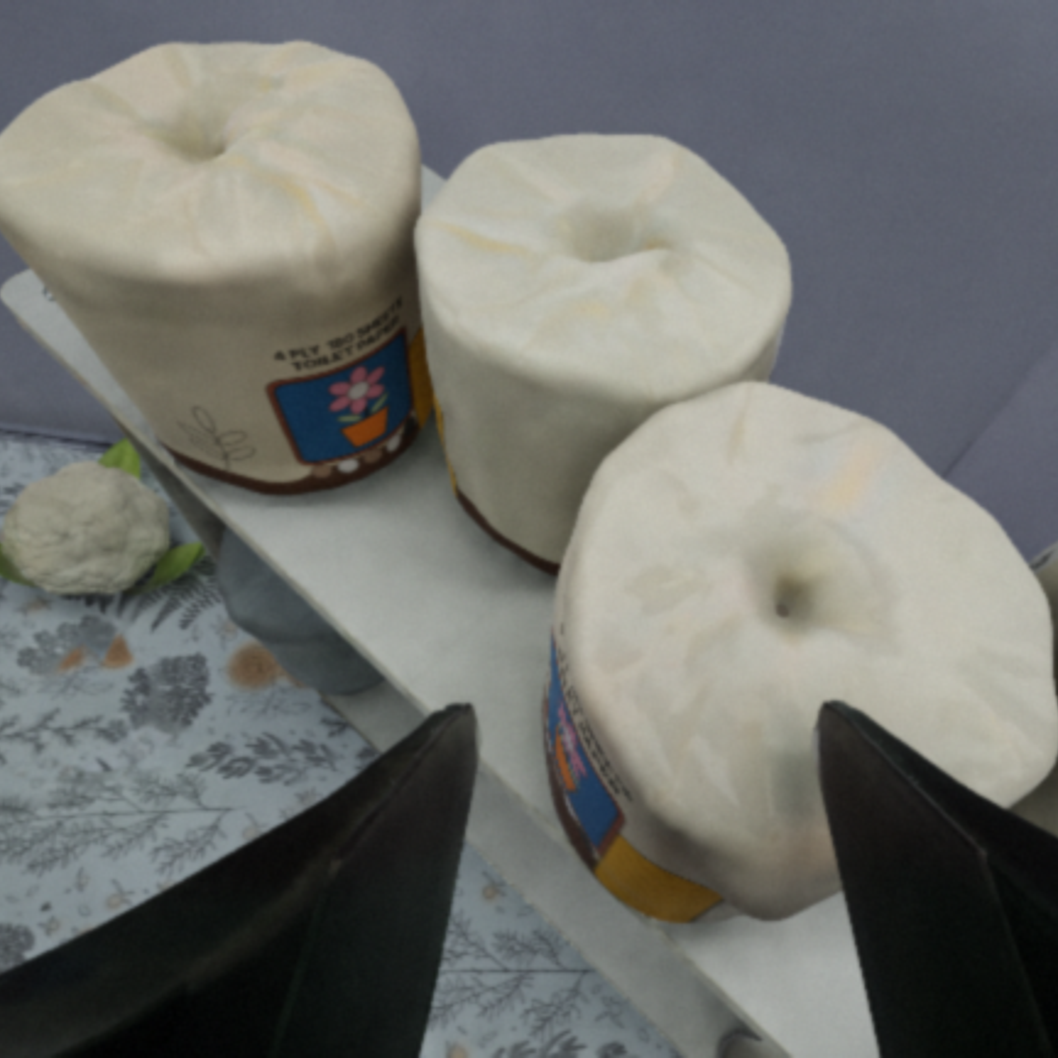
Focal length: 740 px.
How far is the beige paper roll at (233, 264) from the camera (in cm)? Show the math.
Real size ≈ 12.1 cm
Edge pixels: (103, 364), (415, 128)
Size in the image = √((415 - 103)² + (364 - 128)²) = 391 px
Distance = focal length × real size / size in the image = 740 × 12.1 / 391 = 22.9 cm
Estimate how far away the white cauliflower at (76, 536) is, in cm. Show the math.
Real size ≈ 10.2 cm
Edge pixels: (44, 477), (108, 594)
Size in the image = √((108 - 44)² + (594 - 477)²) = 133 px
Distance = focal length × real size / size in the image = 740 × 10.2 / 133 = 56.8 cm
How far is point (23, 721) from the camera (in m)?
0.557
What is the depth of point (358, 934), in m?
0.079
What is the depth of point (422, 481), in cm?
29.7
